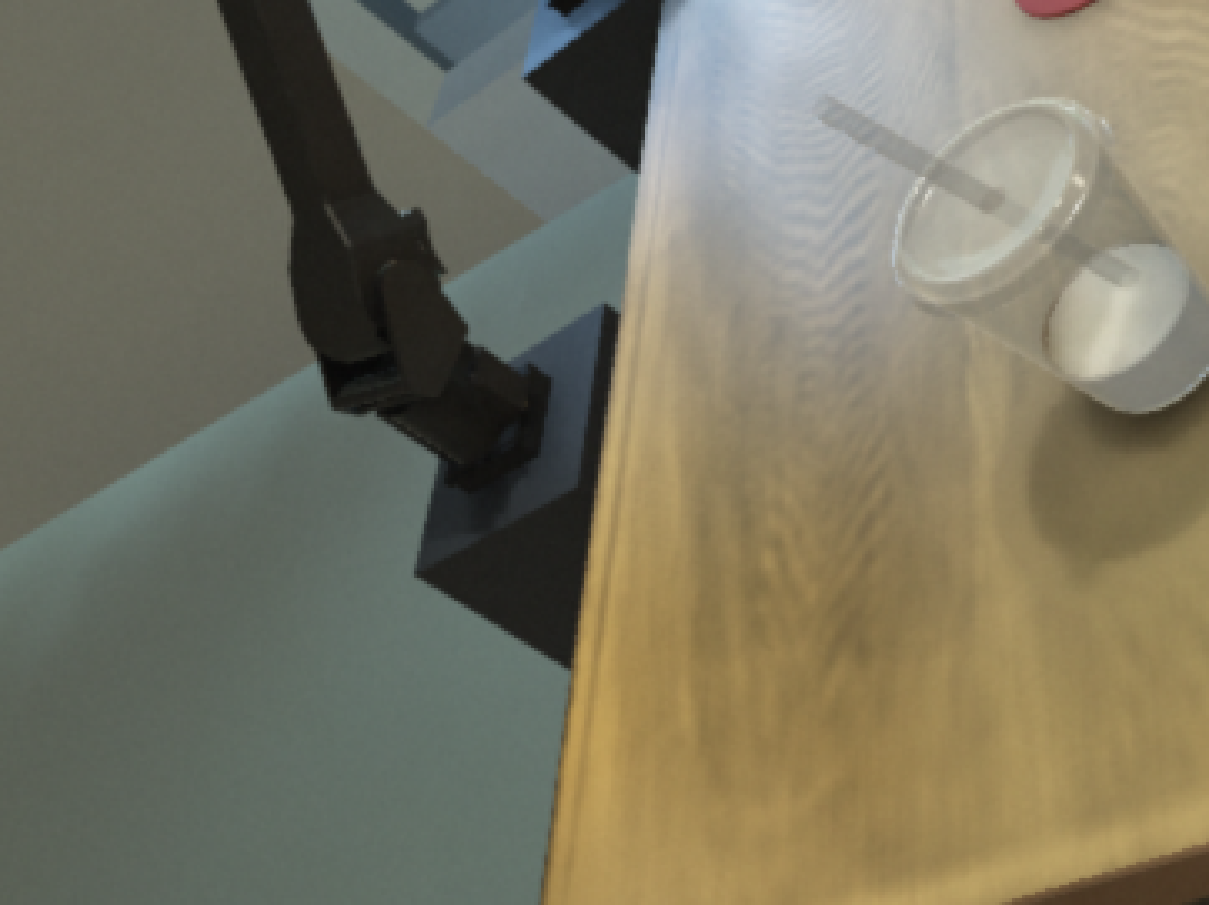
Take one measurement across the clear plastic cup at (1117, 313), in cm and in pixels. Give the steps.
Actual span ~ 6.5 cm
Edge pixels: (1056, 377), (1179, 250)
Span in the image = sqrt((1179 - 1056)**2 + (377 - 250)**2) = 177 px
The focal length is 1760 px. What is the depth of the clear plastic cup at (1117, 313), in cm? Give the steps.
Depth = focal length * actual span / span in the image = 1760 * 6.5 / 177 = 64.6 cm
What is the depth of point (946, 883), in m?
0.629
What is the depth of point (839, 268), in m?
0.889
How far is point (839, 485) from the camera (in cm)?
79.4
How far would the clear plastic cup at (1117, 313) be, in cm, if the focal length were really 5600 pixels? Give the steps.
Depth = focal length * actual span / span in the image = 5600 * 6.5 / 177 = 205.6 cm
